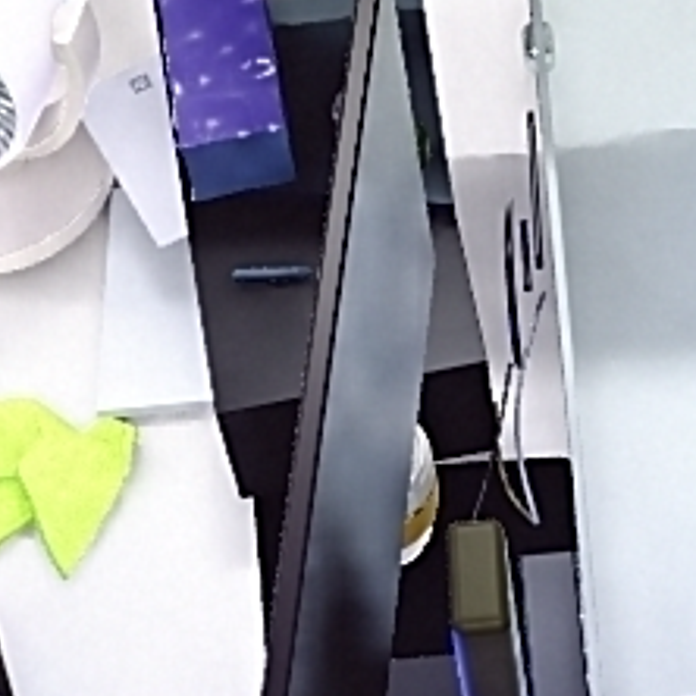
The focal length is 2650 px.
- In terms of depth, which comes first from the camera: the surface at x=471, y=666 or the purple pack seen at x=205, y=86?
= surface at x=471, y=666
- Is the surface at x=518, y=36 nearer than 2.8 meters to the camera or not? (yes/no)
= yes
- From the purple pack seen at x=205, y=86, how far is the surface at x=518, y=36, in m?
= 0.36
